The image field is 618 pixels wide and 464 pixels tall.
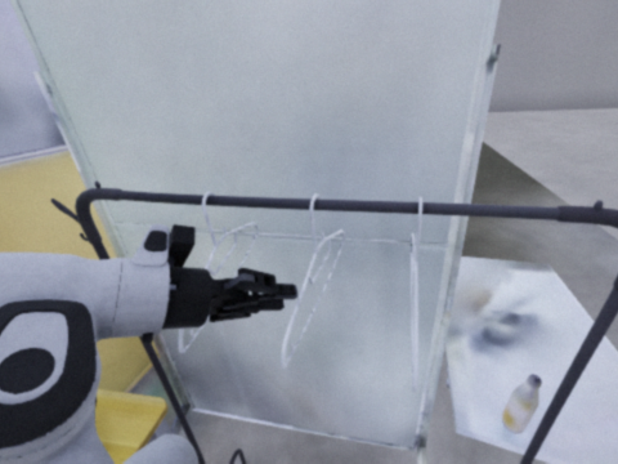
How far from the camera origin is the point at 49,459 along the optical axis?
31.5cm

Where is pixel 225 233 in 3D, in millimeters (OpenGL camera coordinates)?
(-166, -4, -633)

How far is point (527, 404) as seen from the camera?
66.0 centimetres

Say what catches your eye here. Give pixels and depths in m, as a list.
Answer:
- bottle [519,402]: 0.672 m
- hanger [285,342]: 0.421 m

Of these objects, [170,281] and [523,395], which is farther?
[523,395]

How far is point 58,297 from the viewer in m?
0.30

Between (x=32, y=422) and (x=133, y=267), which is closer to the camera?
(x=32, y=422)

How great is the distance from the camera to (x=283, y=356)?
1.369 ft

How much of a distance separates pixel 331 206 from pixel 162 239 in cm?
24.6

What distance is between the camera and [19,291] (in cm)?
28.9

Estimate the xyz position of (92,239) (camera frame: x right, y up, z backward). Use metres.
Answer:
(-0.468, -0.015, -0.705)

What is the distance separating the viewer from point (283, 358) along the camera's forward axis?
41.7 centimetres

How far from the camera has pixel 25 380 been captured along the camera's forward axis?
0.25 m

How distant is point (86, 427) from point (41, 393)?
0.421 ft

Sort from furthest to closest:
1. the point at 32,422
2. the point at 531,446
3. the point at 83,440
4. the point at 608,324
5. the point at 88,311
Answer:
the point at 531,446, the point at 608,324, the point at 83,440, the point at 88,311, the point at 32,422

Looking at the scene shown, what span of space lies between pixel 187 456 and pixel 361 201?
495 millimetres

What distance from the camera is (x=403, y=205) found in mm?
461

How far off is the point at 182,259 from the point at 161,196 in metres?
0.23
